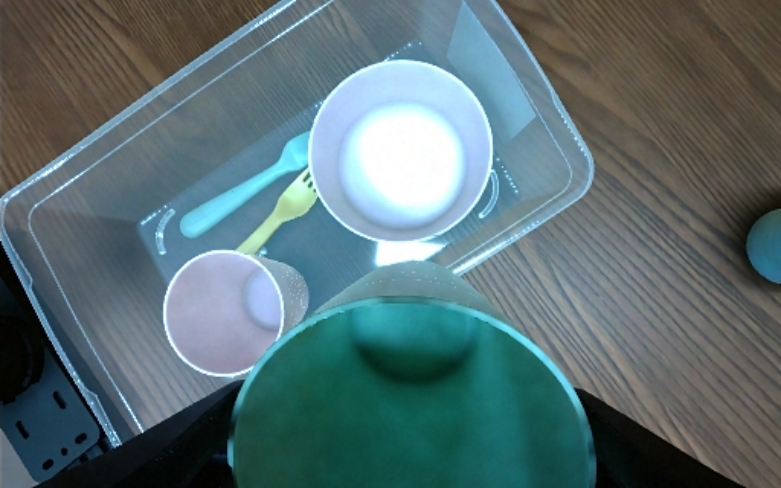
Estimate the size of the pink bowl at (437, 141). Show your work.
Real size ≈ 11.9 cm
Edge pixels: (400, 59), (400, 243)
Size in the image = 243 − 59 = 184 px
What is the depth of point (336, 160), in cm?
27.5
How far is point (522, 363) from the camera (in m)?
0.103
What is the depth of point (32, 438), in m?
0.295
